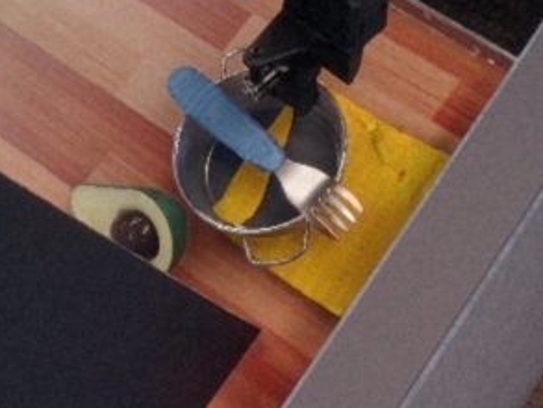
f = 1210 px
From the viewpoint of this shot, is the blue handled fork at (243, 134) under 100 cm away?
Yes.
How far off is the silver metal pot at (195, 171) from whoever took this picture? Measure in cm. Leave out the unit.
68.6
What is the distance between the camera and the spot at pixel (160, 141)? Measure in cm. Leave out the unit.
71.6
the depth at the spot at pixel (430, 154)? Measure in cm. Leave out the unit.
66.6
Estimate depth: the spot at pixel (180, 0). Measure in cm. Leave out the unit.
74.3
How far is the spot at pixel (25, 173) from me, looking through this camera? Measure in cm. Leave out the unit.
72.9
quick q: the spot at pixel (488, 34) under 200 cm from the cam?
Yes.
